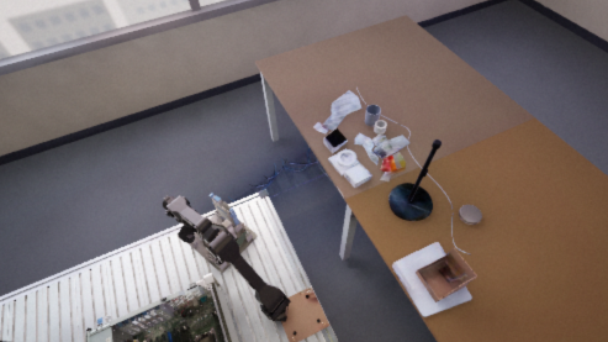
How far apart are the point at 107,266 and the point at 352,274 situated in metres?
1.39

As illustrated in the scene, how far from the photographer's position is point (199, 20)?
250.2cm

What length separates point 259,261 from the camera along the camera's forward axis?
53.01 inches

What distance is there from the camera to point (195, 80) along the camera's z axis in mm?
2979

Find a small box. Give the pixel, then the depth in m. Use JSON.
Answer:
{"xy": [361, 175], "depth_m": 1.623}

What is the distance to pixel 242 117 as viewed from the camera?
2.99 m

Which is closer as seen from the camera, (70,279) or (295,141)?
(70,279)

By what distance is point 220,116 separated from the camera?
3007 millimetres

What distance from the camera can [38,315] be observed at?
1249 mm

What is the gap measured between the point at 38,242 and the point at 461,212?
8.957ft

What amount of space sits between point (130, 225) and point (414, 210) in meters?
1.98

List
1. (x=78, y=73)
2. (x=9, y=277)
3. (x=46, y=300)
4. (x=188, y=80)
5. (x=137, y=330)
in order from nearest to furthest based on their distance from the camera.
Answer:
(x=137, y=330)
(x=46, y=300)
(x=9, y=277)
(x=78, y=73)
(x=188, y=80)

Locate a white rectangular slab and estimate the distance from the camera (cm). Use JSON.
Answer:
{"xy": [407, 279], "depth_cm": 135.1}

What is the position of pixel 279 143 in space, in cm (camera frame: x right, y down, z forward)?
(-20.7, -22.8, 279.8)

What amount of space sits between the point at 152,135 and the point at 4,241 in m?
1.26

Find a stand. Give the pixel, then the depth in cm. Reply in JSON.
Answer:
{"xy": [401, 201], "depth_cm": 154.8}

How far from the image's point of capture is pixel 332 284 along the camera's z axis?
210.3 centimetres

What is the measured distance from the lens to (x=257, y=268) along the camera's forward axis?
4.360 feet

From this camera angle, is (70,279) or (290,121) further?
(290,121)

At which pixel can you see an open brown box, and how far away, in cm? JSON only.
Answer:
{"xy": [440, 283], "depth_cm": 133.5}

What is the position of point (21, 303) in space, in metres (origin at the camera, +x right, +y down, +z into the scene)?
(-1.090, 0.509, 1.278)
